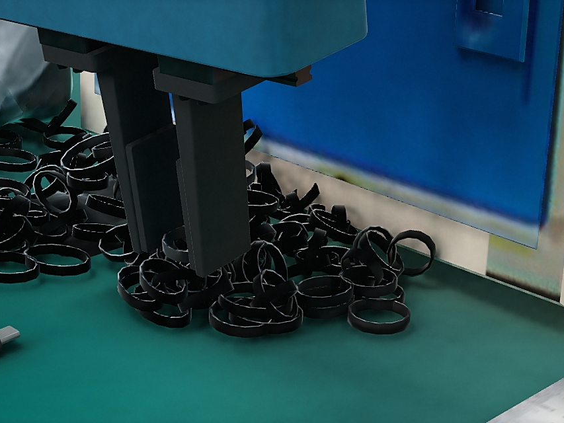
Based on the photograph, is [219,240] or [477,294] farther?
[477,294]

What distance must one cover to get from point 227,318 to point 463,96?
0.390 ft

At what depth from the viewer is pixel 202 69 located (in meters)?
0.396

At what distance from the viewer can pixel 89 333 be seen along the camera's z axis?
1.555ft

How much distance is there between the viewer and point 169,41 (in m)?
0.394

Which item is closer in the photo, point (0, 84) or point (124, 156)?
point (124, 156)

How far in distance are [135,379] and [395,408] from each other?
86mm

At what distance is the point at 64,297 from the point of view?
50.3cm

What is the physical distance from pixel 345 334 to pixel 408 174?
0.074m

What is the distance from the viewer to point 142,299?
1.583 feet

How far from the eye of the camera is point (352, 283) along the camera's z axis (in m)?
0.497

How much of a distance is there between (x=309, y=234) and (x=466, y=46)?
128 millimetres

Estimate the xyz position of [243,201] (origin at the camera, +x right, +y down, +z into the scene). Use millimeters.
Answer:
(-13, -3, 452)

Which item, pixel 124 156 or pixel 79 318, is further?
pixel 79 318

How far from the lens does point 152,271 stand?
497 millimetres

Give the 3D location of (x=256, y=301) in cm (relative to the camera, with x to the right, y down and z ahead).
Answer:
(-0.9, 3.2, 47.5)

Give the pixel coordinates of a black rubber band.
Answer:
(351, 312)

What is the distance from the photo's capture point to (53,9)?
1.400ft
